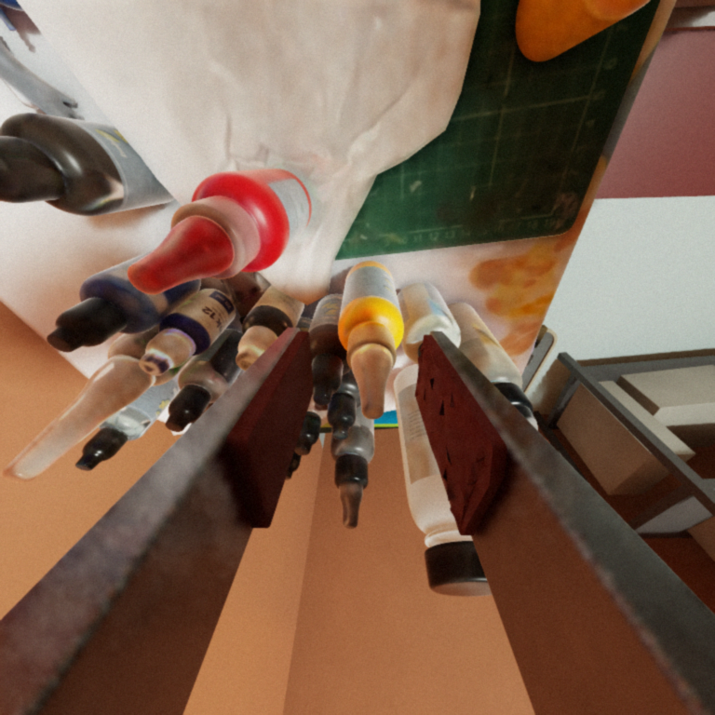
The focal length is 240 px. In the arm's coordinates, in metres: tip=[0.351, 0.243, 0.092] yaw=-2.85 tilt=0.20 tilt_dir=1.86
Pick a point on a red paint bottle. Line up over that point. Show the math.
Red paint bottle: at (270, 202)
Going straight down, the gripper lands at: (364, 256)
Offset right in the picture ≈ -0.036 m
Offset up in the picture ≈ 0.038 m
Picture right, in the arm's axes = (cos(yaw), sin(yaw)) = (cos(-2.85), sin(-2.85)) = (-0.958, -0.287)
Picture up, in the arm's axes = (-sin(yaw), cos(yaw)) = (0.287, -0.958)
Move = offset right × picture right + offset up × picture up = -0.036 × (-0.958, -0.287) + 0.038 × (0.287, -0.958) = (0.045, -0.026) m
Goal = tip + move = (0.351, 0.243) + (0.045, -0.026) = (0.396, 0.217) m
Distance to move = √(0.045² + (-0.026)²) = 0.052 m
Lined up before the move (within 0.02 m)? 0.052 ≥ 0.02, so no
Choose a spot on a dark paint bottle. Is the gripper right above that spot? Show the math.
Dark paint bottle: at (95, 150)
Going straight down, the gripper lands at: (364, 256)
Offset right in the picture ≈ -0.109 m
Offset up in the picture ≈ 0.051 m
Picture right, in the arm's axes = (cos(yaw), sin(yaw)) = (cos(-2.85), sin(-2.85)) = (-0.958, -0.287)
Picture up, in the arm's axes = (-sin(yaw), cos(yaw)) = (0.287, -0.958)
Move = offset right × picture right + offset up × picture up = -0.109 × (-0.958, -0.287) + 0.051 × (0.287, -0.958) = (0.119, -0.018) m
Goal = tip + move = (0.351, 0.243) + (0.119, -0.018) = (0.470, 0.225) m
Distance to move = √(0.119² + (-0.018)²) = 0.120 m
Lined up (within 0.02 m)? 0.120 ≥ 0.02, so no
